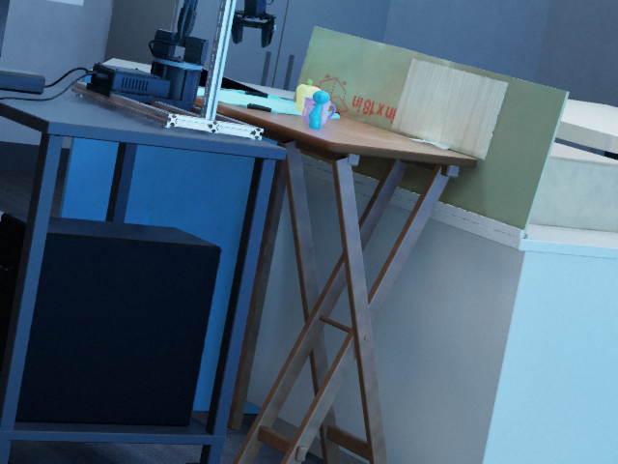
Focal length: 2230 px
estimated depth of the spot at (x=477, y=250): 4.16m
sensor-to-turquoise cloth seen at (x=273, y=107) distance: 4.43m
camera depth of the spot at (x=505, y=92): 4.15m
